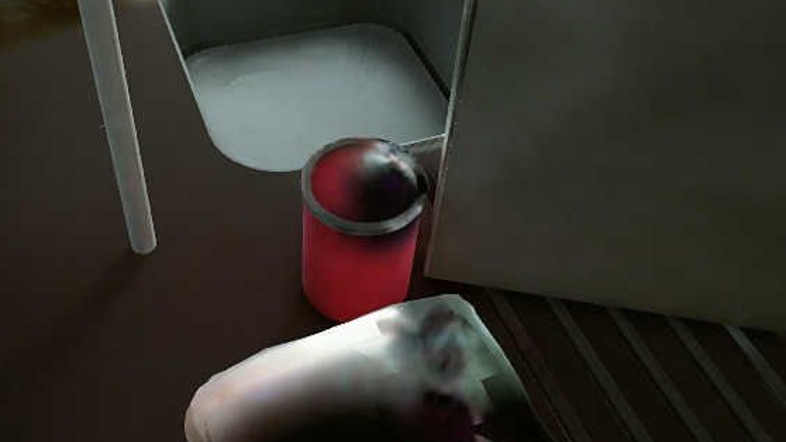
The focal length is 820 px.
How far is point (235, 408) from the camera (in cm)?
41.3
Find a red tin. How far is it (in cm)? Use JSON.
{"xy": [344, 245], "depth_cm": 52.5}
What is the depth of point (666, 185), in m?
0.528
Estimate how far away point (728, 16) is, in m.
0.436
